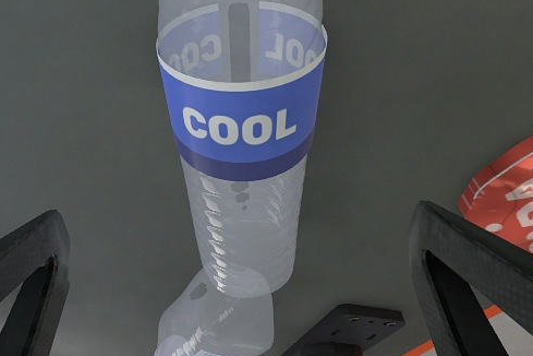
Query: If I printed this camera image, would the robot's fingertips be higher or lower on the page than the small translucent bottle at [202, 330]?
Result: Higher.
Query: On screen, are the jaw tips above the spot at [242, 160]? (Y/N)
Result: N.
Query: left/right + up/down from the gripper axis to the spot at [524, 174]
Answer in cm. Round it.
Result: Right 17cm, down 5cm.
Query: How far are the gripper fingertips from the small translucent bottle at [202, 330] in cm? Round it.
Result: 19cm.
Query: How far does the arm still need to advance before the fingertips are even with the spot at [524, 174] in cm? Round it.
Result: 9cm.
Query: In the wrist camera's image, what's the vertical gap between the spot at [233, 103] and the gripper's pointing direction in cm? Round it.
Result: Up 2cm.
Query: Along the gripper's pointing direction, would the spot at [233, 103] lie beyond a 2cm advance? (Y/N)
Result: Y.
